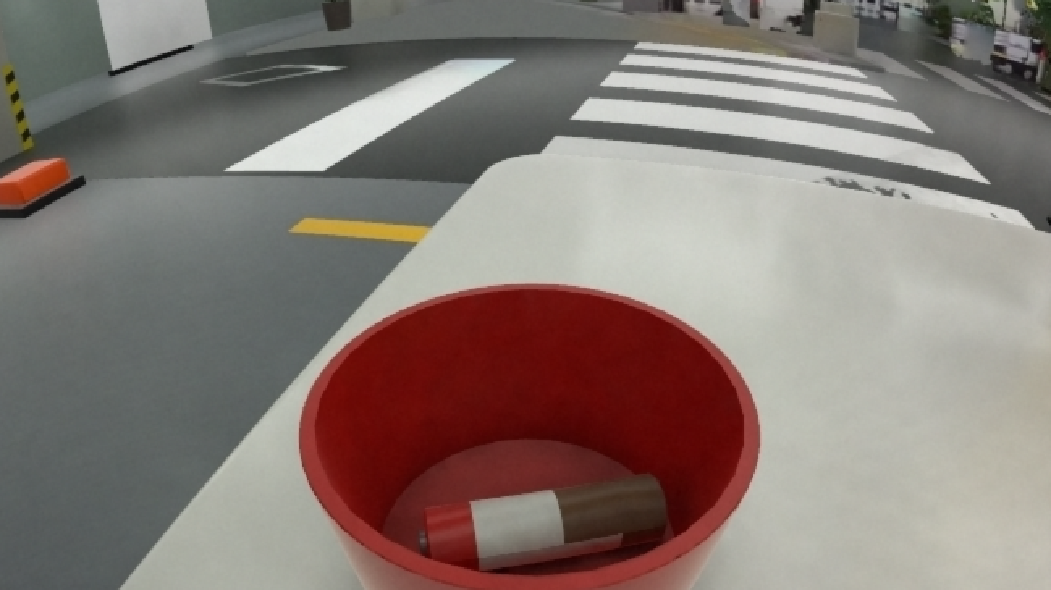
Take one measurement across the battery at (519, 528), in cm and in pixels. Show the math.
Physical span ≈ 5.0 cm
Edges: (419, 544), (666, 506)
Span in pixels = √((666 − 419)² + (544 − 506)²) = 250 px
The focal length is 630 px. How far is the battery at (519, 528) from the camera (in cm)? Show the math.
Distance from the camera = focal length × physical span / span in pixels = 630 × 5.0 / 250 = 12.6 cm
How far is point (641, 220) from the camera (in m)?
0.269
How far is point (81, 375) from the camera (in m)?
1.443
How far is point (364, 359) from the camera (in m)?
0.127
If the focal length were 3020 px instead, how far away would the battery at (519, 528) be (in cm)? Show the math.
Distance from the camera = focal length × physical span / span in pixels = 3020 × 5.0 / 250 = 60.4 cm
